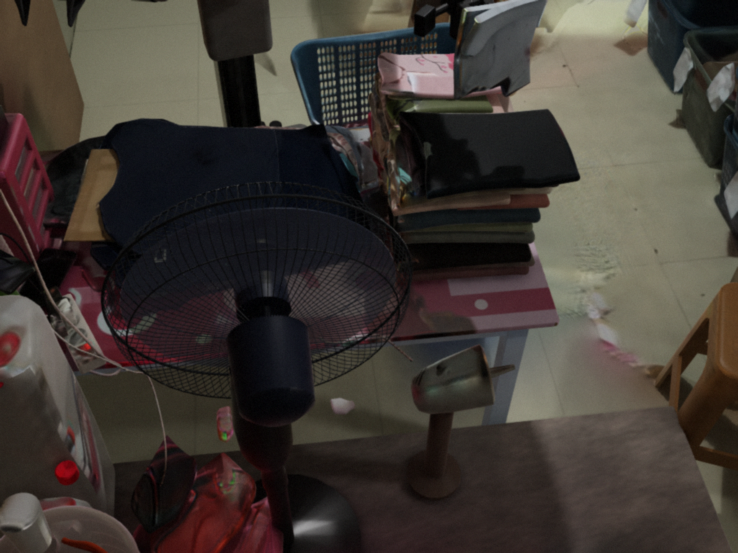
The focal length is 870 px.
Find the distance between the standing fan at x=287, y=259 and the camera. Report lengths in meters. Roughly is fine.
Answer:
About 1.3 meters
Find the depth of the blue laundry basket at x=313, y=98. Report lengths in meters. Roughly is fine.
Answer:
About 2.6 meters
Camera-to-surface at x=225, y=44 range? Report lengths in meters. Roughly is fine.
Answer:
About 2.2 meters
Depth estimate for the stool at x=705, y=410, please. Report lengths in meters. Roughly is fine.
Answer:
About 2.0 meters
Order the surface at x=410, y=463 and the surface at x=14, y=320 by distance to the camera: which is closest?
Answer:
The surface at x=14, y=320
